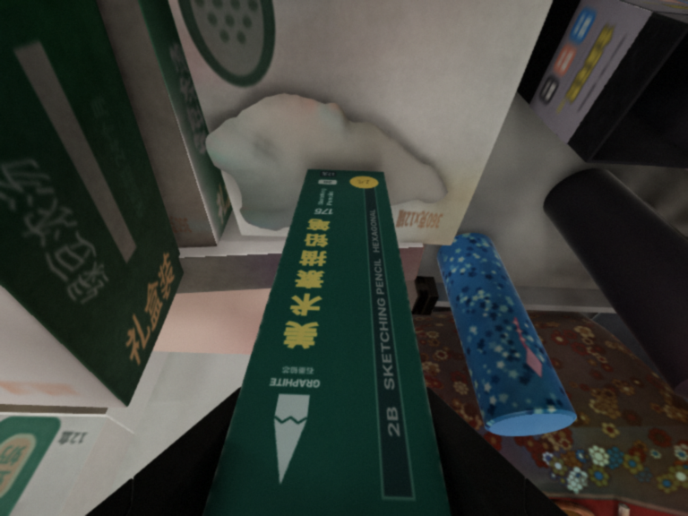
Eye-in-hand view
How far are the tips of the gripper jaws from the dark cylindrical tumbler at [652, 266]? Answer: About 9.6 inches
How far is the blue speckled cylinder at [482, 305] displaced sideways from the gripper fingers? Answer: Right by 5.0 inches
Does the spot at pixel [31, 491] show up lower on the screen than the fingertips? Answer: Yes
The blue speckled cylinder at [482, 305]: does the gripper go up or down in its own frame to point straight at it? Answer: Down
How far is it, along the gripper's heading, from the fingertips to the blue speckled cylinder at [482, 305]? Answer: About 6.5 inches
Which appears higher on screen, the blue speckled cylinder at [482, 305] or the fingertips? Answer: The blue speckled cylinder at [482, 305]
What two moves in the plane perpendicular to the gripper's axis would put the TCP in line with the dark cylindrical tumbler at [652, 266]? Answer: Right by 8.4 inches, down by 0.7 inches
